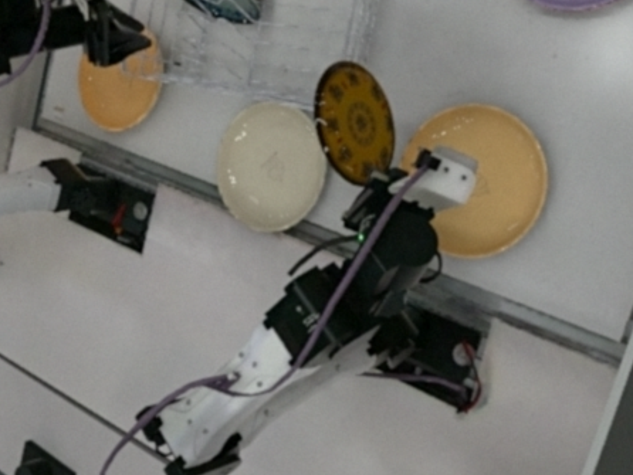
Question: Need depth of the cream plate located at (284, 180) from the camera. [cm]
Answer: 115.7 cm

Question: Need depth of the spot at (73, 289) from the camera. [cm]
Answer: 140.8 cm

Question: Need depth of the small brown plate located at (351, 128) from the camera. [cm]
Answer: 92.0 cm

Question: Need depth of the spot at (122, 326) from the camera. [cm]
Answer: 134.4 cm

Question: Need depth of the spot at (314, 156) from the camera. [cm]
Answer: 113.0 cm

